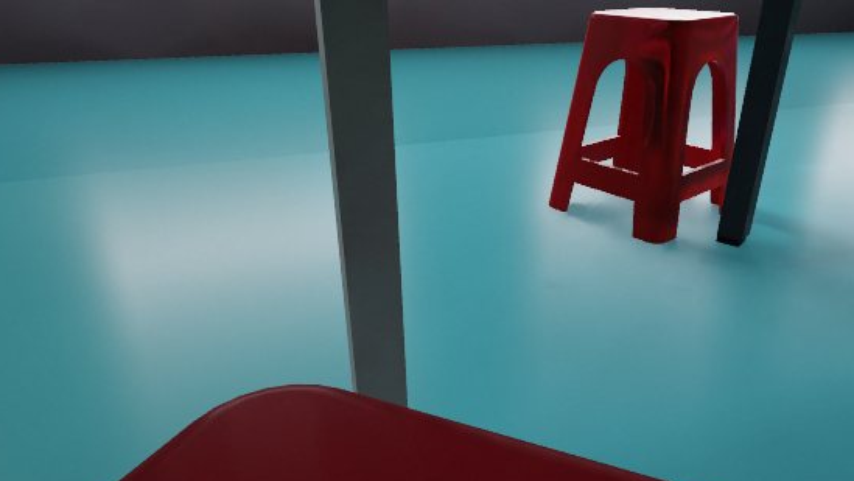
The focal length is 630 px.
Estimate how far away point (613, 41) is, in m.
1.38
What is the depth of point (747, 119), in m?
1.28
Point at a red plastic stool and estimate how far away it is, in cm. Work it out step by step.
Position in the image: (666, 66)
Endpoints: (633, 217), (674, 9)
Size in pixels = sqrt((674 - 633)^2 + (217 - 9)^2) = 212 px
True size ≈ 44.3 cm
Distance from the camera = focal length * true size / size in pixels = 630 * 44.3 / 212 = 131.6 cm
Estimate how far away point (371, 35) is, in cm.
57.1
